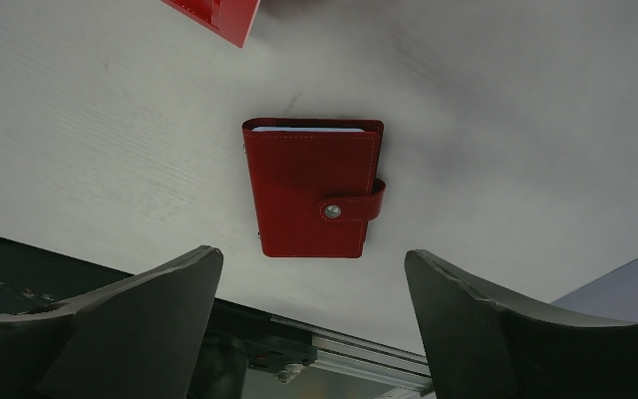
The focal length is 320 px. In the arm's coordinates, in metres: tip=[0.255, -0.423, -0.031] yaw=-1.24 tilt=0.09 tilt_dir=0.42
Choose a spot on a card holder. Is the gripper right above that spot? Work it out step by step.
Card holder: pixel (308, 212)
Going straight down, the gripper lands at: (315, 172)
Gap right in the image ≈ -0.005 m
Gap up in the image ≈ -0.033 m
Image right, in the arm's axes = (cos(yaw), sin(yaw)) = (cos(-1.24), sin(-1.24)) = (0.325, -0.946)
Image up, in the arm's axes = (-sin(yaw), cos(yaw)) = (0.946, 0.325)
Move = gap right × image right + gap up × image up = -0.005 × (0.325, -0.946) + (-0.033) × (0.946, 0.325) = (-0.033, -0.006) m
Goal = tip + move = (0.255, -0.423) + (-0.033, -0.006) = (0.222, -0.429) m
Length of the move = √((-0.033)² + (-0.006)²) = 0.034 m
Lined up (within 0.02 m)? 0.034 ≥ 0.02, so no
